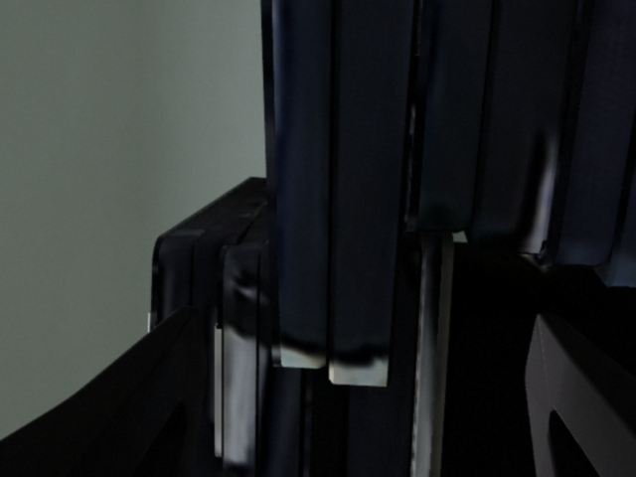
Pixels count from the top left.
Q1. Is the spot at pixel (483,101) less than 0.07 m out from the lens? Yes or no?
A1. No

Q2. Does the spot at pixel (487,144) appear deeper in the image than the spot at pixel (599,305)? Yes or no?
A2. No

Q3. Is the spot at pixel (368,178) nearer than 0.18 m to the camera or not? Yes or no?
A3. Yes

Q4. Pick the nearer of the spot at pixel (326,170) and the spot at pixel (113,475).
A4. spot at pixel (113,475)

Q5. How far does the spot at pixel (466,151) sit from the spot at pixel (326,170)? Give it in m. Digits only.
A5. 0.026

Q6. Give me the range from the camera to the spot at pixel (466,151). Give it in m. Digits only.
A6. 0.133

